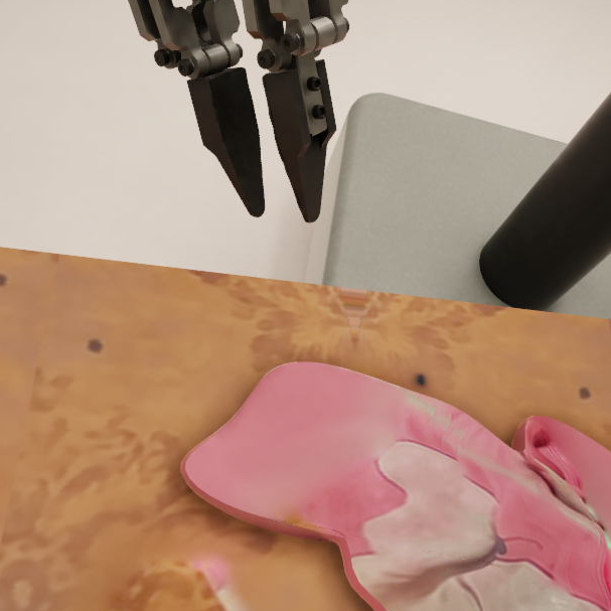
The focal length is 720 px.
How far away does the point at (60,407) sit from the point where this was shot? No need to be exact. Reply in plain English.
The distance from the camera to the point at (60,407) comes out to 34 centimeters.
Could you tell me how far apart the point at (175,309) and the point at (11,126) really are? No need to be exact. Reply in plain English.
The 3D distance between the point at (175,309) and the point at (11,126) comes to 107 centimeters.
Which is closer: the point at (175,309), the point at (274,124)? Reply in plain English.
The nearer to the camera, of the point at (175,309) and the point at (274,124), is the point at (274,124).
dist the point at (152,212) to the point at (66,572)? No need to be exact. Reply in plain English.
The point at (152,212) and the point at (66,572) are 101 centimeters apart.
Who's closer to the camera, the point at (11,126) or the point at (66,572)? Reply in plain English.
Of the point at (11,126) and the point at (66,572), the camera is closer to the point at (66,572).
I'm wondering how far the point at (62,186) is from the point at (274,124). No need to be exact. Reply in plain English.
From the point at (274,124) to the point at (62,186) it is 108 centimeters.
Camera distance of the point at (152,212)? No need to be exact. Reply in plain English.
The estimated depth of the point at (152,212) from the camera is 127 centimeters.
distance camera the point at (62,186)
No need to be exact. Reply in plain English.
Relative to the camera, the point at (62,186) sits at a depth of 125 centimeters.
